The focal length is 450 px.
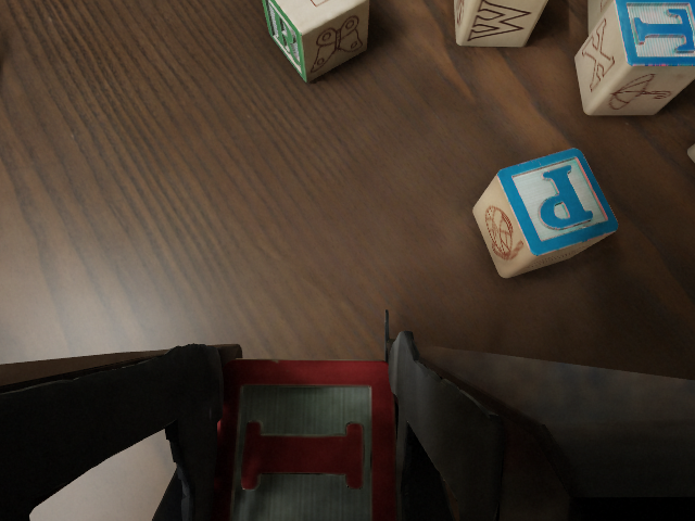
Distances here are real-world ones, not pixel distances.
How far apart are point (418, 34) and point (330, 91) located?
0.047 meters

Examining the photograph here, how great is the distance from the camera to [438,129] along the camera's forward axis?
0.181m

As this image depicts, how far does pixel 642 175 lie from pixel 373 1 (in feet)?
0.437

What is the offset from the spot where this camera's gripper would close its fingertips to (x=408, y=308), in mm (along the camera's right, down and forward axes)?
(29, -7, 66)

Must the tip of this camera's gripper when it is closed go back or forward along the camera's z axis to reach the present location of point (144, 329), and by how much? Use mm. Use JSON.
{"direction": "forward", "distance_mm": 64}

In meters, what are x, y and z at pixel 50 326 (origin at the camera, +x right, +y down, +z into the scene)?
(-0.104, 0.023, 0.160)

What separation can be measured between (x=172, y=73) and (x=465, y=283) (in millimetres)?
146

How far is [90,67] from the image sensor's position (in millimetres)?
189

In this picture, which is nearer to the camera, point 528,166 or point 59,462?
point 59,462

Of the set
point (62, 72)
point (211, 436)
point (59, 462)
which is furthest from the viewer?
point (62, 72)

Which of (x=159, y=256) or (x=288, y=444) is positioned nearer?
(x=288, y=444)

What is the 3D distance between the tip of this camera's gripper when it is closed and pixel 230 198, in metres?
0.099

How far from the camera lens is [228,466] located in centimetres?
7.3

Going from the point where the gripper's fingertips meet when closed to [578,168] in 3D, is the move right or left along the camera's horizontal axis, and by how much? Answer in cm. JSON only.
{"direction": "right", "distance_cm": 8.0}

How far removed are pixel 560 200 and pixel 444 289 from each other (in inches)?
1.92

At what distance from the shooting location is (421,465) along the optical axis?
7.5 cm

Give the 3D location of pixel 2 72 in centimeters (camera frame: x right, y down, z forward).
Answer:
(-14.2, -7.8, 18.9)

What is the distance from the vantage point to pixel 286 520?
0.071 m

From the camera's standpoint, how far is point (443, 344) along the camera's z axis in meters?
0.158

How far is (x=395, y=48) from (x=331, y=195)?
0.073 meters

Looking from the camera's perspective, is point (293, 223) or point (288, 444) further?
point (293, 223)

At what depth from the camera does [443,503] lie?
0.229 ft

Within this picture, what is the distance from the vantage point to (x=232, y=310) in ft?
0.530

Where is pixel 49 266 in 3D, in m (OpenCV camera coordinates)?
(-0.108, 0.002, 0.166)

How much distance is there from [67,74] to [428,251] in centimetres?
16.4

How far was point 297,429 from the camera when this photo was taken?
75 millimetres

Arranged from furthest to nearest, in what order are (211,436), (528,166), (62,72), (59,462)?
(62,72)
(528,166)
(211,436)
(59,462)
